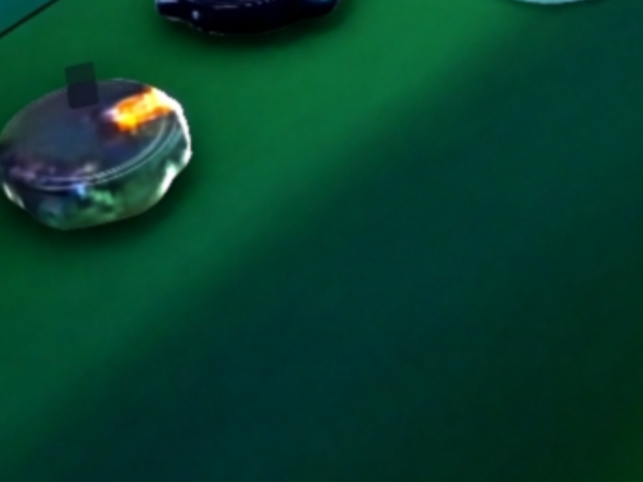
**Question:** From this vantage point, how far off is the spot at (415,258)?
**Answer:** 355mm

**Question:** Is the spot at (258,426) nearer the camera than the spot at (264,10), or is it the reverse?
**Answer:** the spot at (258,426)

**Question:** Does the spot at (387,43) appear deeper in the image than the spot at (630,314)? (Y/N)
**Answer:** Y

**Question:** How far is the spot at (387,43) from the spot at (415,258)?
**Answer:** 89mm

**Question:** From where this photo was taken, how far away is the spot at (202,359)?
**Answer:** 339mm

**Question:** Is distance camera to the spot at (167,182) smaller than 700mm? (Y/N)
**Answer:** Y

